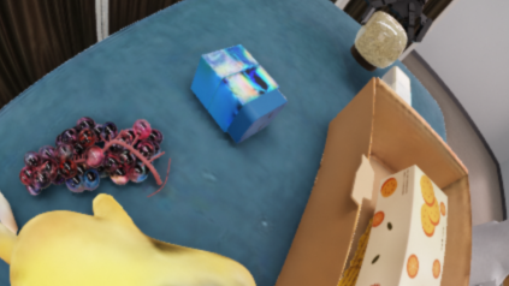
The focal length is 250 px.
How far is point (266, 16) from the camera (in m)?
0.47
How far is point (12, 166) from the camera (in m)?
0.20
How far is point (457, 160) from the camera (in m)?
0.27
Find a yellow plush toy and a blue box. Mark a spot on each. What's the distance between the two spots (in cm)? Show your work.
Yellow plush toy: at (69, 260), depth ≈ 11.6 cm
Blue box: at (232, 100), depth ≈ 26.1 cm
Gap in the image plane ≈ 14.8 cm
Depth gap = 26.1 - 11.6 = 14.5 cm
Straight-line distance = sqrt(gap in the image plane^2 + depth gap^2) = sqrt(14.8^2 + 14.5^2) = 20.7 cm
